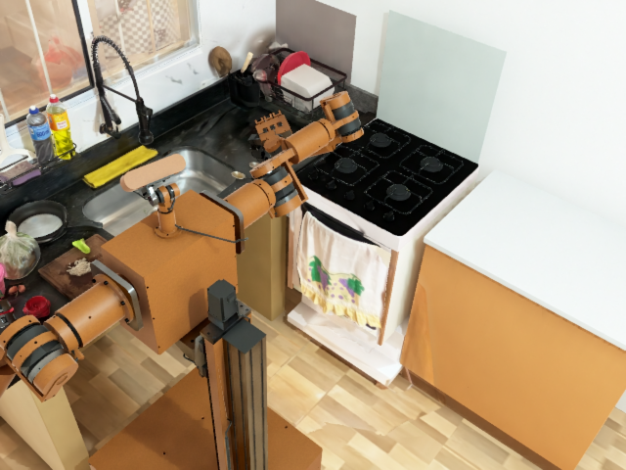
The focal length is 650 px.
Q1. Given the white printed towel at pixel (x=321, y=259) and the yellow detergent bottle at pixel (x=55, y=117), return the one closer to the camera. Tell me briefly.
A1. The yellow detergent bottle, I think.

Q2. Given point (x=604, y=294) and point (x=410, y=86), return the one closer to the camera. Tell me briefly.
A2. Point (x=604, y=294), I think.

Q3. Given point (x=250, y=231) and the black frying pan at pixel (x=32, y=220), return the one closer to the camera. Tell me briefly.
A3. The black frying pan at pixel (x=32, y=220), I think.

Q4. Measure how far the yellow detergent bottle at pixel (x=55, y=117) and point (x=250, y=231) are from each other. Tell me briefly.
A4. About 100 centimetres.

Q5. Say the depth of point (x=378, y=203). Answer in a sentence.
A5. Its depth is about 244 centimetres.

